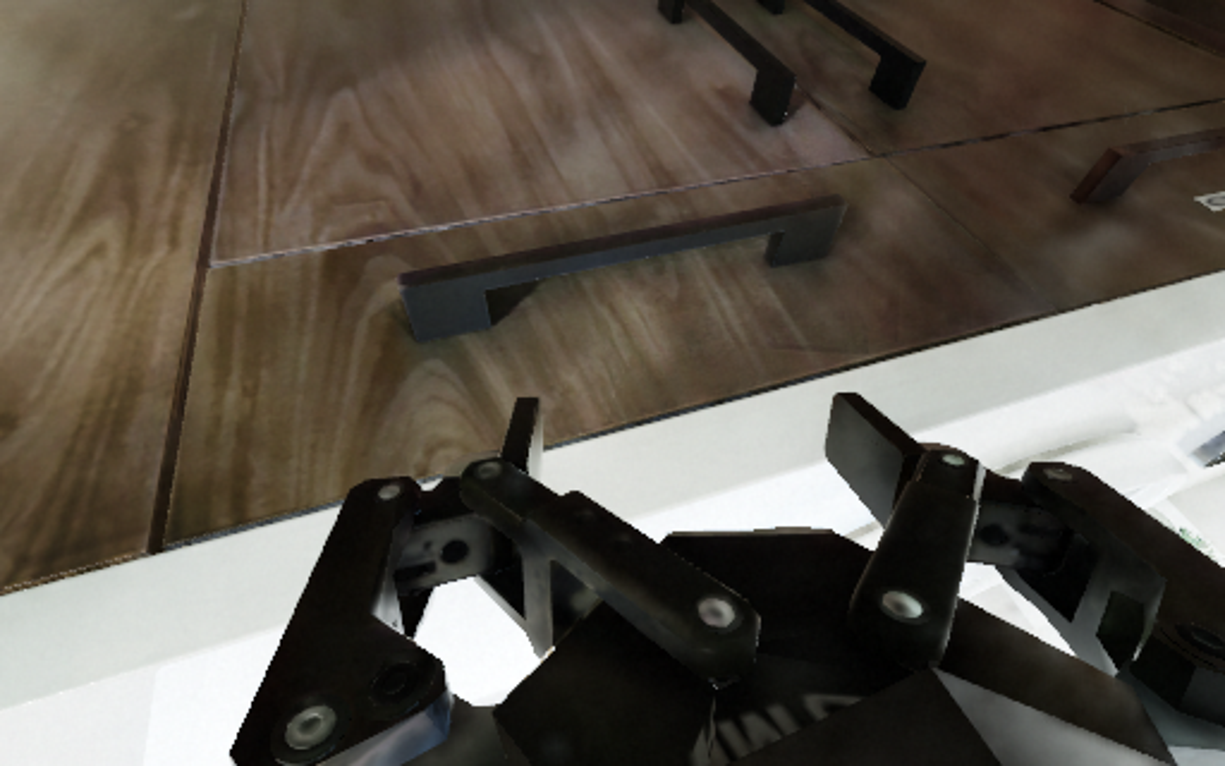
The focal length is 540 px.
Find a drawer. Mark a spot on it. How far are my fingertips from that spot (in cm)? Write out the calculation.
Where the fingertips would meet: at (678, 407), depth ~ 17.3 cm
Drawer: at (735, 264), depth ~ 29.2 cm
Ahead = object depth - fingertip depth = 29.2 - 17.3 = 11.9 cm
Right of the fingertips ~ 4.5 cm
Down from the fingertips ~ -7.1 cm
Total distance = sqrt(ahead**2 + right**2 + down**2) = sqrt(11.9**2 + 4.5**2 + (-7.1)**2) = 14.6 cm
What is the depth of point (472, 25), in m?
0.471
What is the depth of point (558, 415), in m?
0.229
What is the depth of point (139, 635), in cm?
17.1
